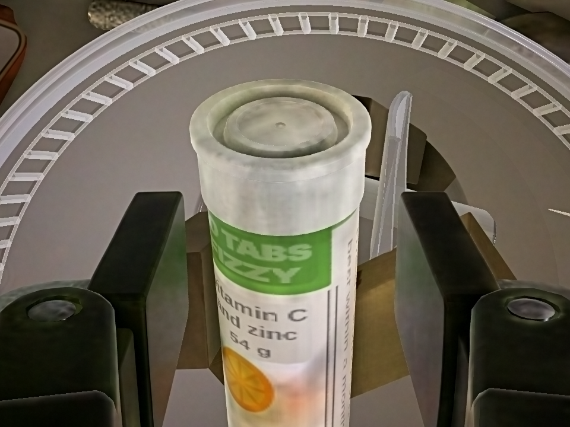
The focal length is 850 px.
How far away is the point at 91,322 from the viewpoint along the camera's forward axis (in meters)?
0.08

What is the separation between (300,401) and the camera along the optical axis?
17.5cm

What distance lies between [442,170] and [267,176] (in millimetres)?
116

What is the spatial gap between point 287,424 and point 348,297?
3.3 cm

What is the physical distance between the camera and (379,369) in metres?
0.20

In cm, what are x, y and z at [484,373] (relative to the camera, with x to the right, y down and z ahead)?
(1.7, 1.4, 7.3)

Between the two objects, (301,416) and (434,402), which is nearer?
(434,402)

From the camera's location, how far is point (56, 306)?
0.08 meters

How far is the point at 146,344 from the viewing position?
96 millimetres

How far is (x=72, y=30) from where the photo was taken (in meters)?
0.26

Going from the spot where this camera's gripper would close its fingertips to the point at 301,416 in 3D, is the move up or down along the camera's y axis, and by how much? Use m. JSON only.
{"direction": "down", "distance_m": 0.037}

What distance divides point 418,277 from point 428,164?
0.455ft

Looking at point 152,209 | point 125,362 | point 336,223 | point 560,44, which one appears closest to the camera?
point 125,362

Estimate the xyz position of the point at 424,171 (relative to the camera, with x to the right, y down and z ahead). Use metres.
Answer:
(0.040, -0.012, 0.246)

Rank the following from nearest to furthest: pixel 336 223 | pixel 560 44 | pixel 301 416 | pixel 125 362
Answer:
pixel 125 362 → pixel 336 223 → pixel 301 416 → pixel 560 44

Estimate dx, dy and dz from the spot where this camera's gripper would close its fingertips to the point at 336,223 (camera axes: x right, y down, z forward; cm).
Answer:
(0.8, -0.4, 2.1)

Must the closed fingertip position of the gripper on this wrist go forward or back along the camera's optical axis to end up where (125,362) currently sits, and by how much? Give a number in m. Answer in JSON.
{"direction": "back", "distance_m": 0.042}

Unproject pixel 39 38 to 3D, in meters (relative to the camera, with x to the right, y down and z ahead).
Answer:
(-0.076, -0.054, 0.263)

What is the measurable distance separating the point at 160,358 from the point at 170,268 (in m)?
0.01

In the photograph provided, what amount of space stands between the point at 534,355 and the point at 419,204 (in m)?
0.05

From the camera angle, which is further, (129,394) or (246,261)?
(246,261)

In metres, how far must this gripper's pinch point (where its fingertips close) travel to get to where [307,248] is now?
0.02

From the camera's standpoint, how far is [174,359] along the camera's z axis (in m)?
0.12

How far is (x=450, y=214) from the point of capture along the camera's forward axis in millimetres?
117

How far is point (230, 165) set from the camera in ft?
0.46

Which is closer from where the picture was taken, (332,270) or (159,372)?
(159,372)
